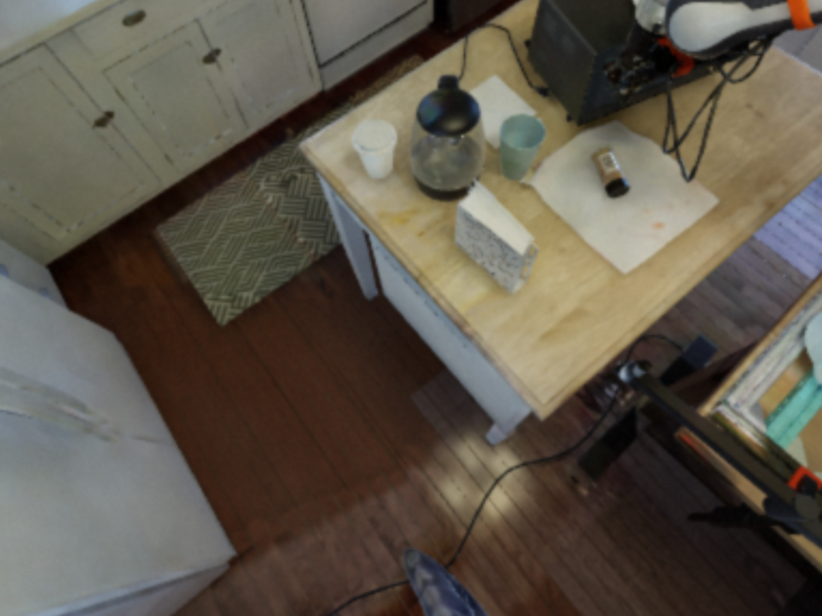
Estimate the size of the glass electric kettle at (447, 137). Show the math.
Real size: about 24.1 cm
Endpoints: (447, 75), (447, 199)
Size in the image = 199 - 75 = 124 px
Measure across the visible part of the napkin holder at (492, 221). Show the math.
Real size: about 14.3 cm
Endpoints: (465, 197), (527, 252)
Size in the image = sqrt((527 - 465)^2 + (252 - 197)^2) = 83 px
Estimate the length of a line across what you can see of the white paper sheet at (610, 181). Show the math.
Real size: about 28.7 cm
Endpoints: (568, 143), (671, 238)
Size in the image = sqrt((671 - 568)^2 + (238 - 143)^2) = 140 px
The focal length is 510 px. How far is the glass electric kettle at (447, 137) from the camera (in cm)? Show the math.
Distance = focal length * real size / size in the image = 510 * 24.1 / 124 = 99.1 cm
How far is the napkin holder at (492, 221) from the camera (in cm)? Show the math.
Distance = focal length * real size / size in the image = 510 * 14.3 / 83 = 87.9 cm
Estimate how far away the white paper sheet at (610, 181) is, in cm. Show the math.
Distance = focal length * real size / size in the image = 510 * 28.7 / 140 = 104.5 cm
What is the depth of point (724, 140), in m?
1.102
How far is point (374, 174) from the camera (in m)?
1.119
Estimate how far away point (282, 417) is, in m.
1.820
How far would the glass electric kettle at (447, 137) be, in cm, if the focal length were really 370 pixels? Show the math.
Distance = focal length * real size / size in the image = 370 * 24.1 / 124 = 71.9 cm
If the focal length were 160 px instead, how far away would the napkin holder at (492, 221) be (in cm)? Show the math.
Distance = focal length * real size / size in the image = 160 * 14.3 / 83 = 27.6 cm
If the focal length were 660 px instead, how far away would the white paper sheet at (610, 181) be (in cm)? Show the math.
Distance = focal length * real size / size in the image = 660 * 28.7 / 140 = 135.3 cm
